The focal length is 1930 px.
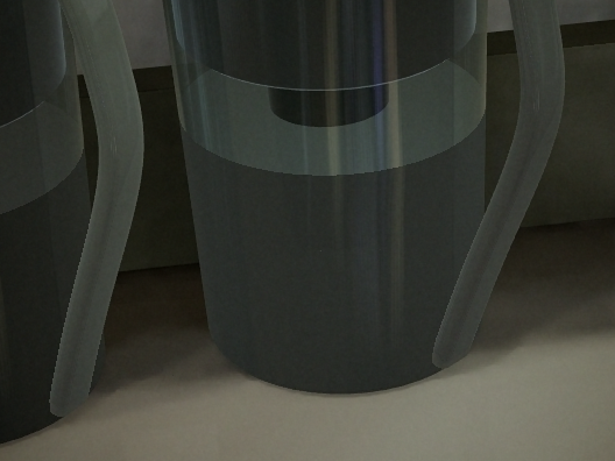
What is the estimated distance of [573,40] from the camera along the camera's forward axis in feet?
3.33

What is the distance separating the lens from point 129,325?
1002mm

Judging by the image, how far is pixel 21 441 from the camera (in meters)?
0.92

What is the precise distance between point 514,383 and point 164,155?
0.734ft

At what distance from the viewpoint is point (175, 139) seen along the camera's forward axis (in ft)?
3.32

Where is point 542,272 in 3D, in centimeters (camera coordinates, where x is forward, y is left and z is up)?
(102.0, -12.4, -2.2)

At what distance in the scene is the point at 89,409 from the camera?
938 mm

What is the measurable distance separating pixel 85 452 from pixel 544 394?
22.0 cm

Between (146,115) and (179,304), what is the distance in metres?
0.10

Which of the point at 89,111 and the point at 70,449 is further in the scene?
the point at 89,111

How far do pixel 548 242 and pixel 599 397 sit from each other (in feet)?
0.48

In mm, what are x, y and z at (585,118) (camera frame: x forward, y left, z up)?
(1029, -148, 60)

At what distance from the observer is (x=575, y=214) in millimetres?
1056

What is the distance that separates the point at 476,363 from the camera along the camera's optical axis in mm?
950

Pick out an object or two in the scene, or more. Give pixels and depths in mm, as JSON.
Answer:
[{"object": "water pitcher", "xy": [323, 163], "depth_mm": 863}]

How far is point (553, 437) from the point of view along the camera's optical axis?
89.4 centimetres

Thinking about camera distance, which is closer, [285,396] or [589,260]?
[285,396]
